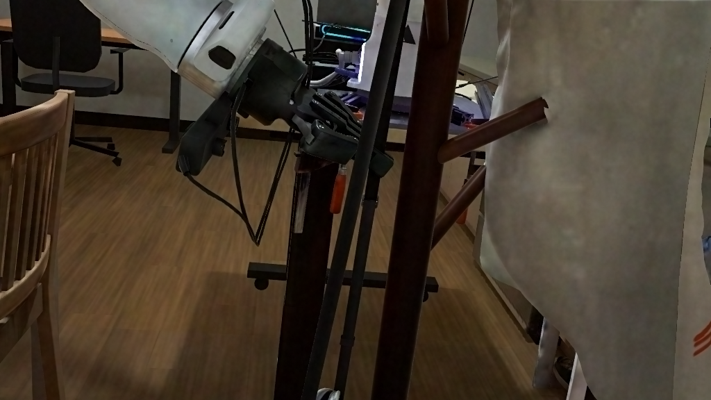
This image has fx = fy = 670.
What is the Euclidean distance between the wooden chair @ column 31, row 280 and the brown coat rack @ column 441, row 46 (meters)? Format: JSON
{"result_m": 1.01}

Is the brown coat rack @ column 441, row 46 out past 0.4 meters from the camera? Format: JSON
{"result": true}

How far are the surface at column 239, row 328 and the surface at column 199, row 161 from each other (meters)? Format: JSON
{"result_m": 1.74}

what is distance of the wooden chair @ column 31, row 280 to the camera
Give it in meters. Format: JSON
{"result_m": 1.26}

how far away is the surface at column 239, row 328 from the camera in this shot
Give it in meters. Format: JSON
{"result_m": 2.29}

